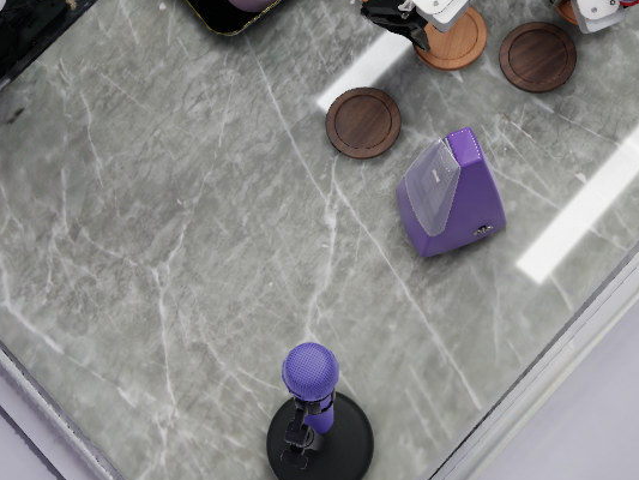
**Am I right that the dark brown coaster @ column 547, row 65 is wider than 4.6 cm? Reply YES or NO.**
YES

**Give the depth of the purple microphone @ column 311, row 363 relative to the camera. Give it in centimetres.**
80.4

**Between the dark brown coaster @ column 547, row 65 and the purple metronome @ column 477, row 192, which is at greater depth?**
dark brown coaster

